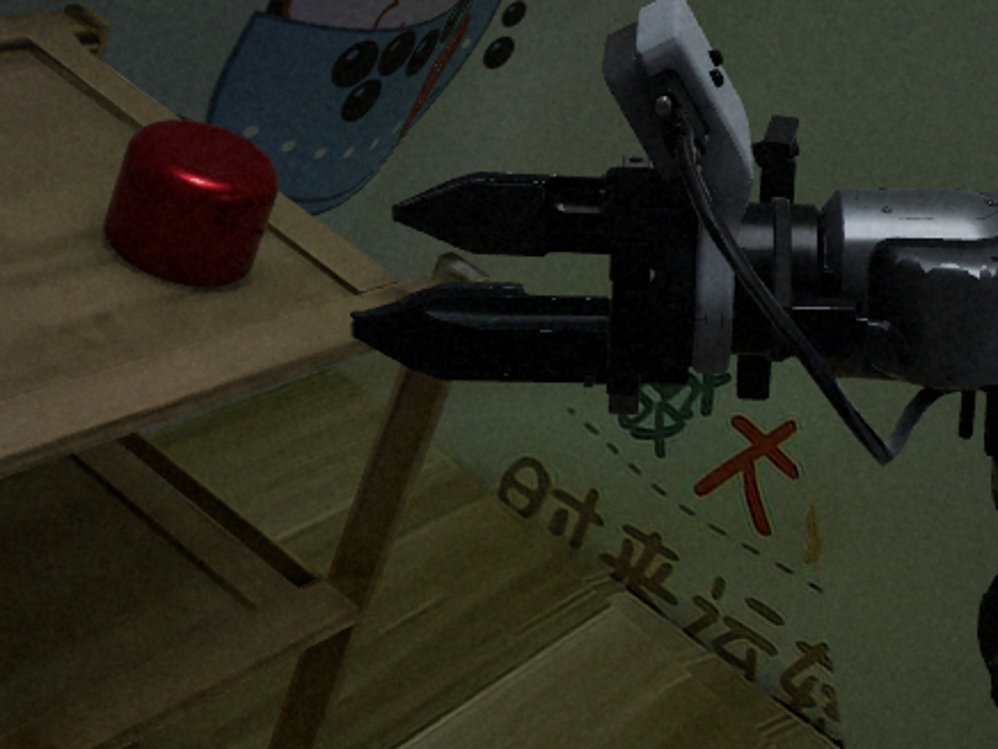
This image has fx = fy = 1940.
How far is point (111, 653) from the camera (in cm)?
67.9
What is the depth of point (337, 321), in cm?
65.1
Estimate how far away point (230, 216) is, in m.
0.629
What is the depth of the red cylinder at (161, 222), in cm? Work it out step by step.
Physical size ≈ 5.1 cm
Edge pixels: (108, 205), (256, 253)
Size in pixels = √((256 − 108)² + (253 − 205)²) = 156 px
Distance = focal length × physical size / size in pixels = 1940 × 5.1 / 156 = 63.4 cm
